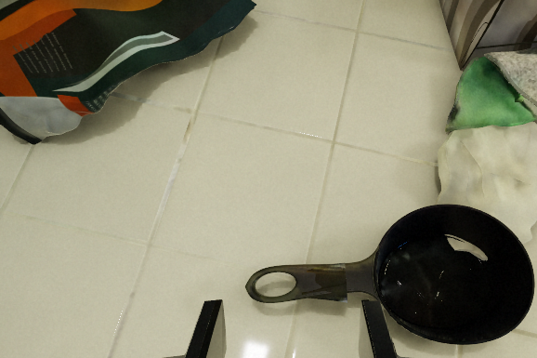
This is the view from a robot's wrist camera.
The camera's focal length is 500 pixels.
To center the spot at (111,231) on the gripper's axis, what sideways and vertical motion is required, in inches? 5.1 inches left; 1.8 inches down
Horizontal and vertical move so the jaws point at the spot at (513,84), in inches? 6.5 inches right; 1.8 inches up
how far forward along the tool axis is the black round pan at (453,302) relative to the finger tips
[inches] 5.5 inches
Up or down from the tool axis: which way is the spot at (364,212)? down
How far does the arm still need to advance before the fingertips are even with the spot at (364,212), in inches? 7.4 inches
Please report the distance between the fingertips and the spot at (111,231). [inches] 8.7 inches
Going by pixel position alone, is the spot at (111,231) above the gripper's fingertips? yes
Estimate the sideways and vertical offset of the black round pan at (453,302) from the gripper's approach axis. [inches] 4.2 inches right; 3.3 inches down
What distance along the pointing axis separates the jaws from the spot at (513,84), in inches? 9.2 inches
